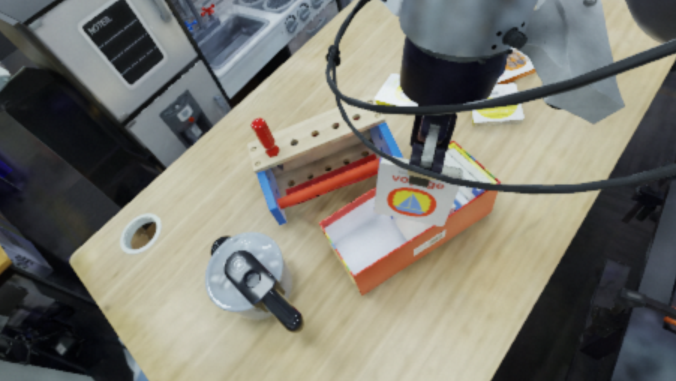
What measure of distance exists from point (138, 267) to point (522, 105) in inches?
32.68

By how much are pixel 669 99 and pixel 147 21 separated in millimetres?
2113

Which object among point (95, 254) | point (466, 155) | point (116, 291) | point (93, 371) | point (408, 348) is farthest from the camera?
point (93, 371)

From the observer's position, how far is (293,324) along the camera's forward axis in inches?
20.12

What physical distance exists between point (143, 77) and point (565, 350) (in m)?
1.53

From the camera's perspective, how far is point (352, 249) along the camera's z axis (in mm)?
656

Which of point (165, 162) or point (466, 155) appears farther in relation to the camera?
point (165, 162)

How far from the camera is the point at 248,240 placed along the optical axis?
600mm

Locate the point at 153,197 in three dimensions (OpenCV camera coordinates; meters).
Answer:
(-0.419, 0.015, 0.813)

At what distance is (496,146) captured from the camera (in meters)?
0.72

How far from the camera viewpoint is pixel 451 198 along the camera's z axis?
430mm

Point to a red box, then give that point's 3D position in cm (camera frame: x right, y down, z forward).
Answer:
(361, 240), at (3.9, 8.8, 66.2)

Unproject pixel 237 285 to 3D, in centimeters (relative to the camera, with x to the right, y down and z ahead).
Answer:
(-15.1, 14.1, 54.6)

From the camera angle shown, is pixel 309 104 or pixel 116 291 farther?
pixel 309 104

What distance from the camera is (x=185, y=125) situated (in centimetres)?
103.2

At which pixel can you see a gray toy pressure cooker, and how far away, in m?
[284, 312], 0.520 m

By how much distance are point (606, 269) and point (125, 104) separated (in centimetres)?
156.5

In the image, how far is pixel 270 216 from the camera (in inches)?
28.65

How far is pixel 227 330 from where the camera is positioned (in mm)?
622
